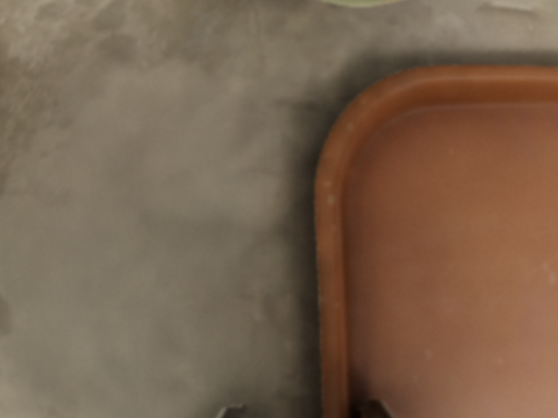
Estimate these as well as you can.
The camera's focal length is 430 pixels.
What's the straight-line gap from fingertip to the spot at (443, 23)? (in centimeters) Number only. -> 12.0
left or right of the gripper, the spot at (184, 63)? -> left
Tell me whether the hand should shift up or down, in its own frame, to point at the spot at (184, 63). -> up
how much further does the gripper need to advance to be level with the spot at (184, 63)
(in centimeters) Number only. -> 5.7
